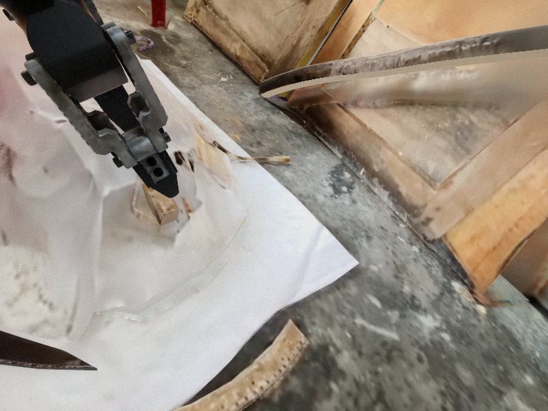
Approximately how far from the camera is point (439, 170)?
44.8 centimetres

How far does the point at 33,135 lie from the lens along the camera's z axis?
0.241 metres

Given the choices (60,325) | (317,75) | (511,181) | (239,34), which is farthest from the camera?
(239,34)

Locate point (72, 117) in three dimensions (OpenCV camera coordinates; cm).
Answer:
(-8.3, -3.6, 12.3)

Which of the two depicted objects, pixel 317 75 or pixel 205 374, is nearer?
pixel 205 374

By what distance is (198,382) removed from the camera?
9.20 inches

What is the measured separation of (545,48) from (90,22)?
42.9cm

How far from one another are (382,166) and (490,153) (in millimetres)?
144

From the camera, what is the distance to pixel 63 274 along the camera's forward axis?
0.238 meters

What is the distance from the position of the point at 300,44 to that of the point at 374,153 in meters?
0.270

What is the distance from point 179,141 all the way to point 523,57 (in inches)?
15.56

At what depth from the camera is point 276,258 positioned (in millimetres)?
344

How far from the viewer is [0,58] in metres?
0.240

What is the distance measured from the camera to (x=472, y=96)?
41.9 cm

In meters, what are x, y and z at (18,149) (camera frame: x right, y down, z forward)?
(-0.203, -0.044, 0.239)

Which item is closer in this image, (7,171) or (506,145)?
(7,171)

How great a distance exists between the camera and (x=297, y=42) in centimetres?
59.1
